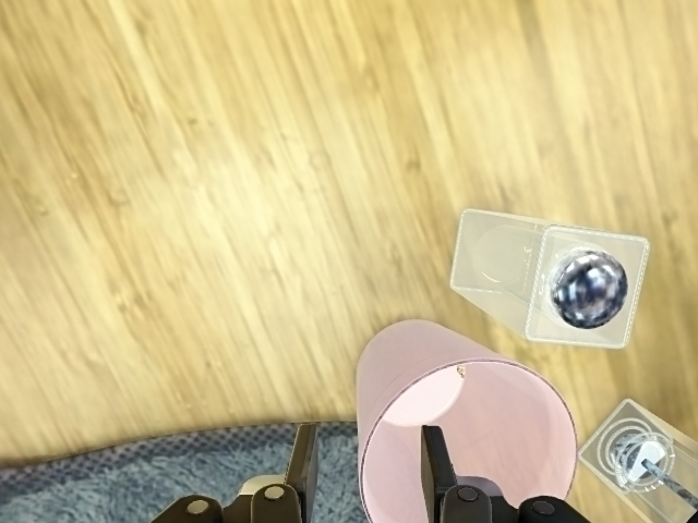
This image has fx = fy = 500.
(1) Move the end effector until it points at the surface at x=410, y=96 — how far in each direction, sideways and vertical? Reply in plain English.
Solution: 1.8cm right and 13.0cm up to line up with the surface at x=410, y=96.
(2) Quick check: fingertips to the surface at x=272, y=109, along the approach axis, how far? Tell me briefly.
Solution: Approximately 5.6cm.
(3) Give the straight-line distance between the surface at x=648, y=109 and the tool tip. Tell me briefly.
Solution: Something like 20.3cm.
(4) How far does the hand have to reach forward to get level with the surface at x=410, y=96? Answer in a sentence.
Solution: It's 6.6cm.
(5) Looking at the image, how far left or right of the fingertips is the surface at x=272, y=109? Tell me briefly.
Solution: For the surface at x=272, y=109: 4.1cm left.
(6) What's the gripper-frame vertical offset between the gripper's line and the surface at x=272, y=109? Tell me briefly.
Solution: 12.3cm up in the wrist view.
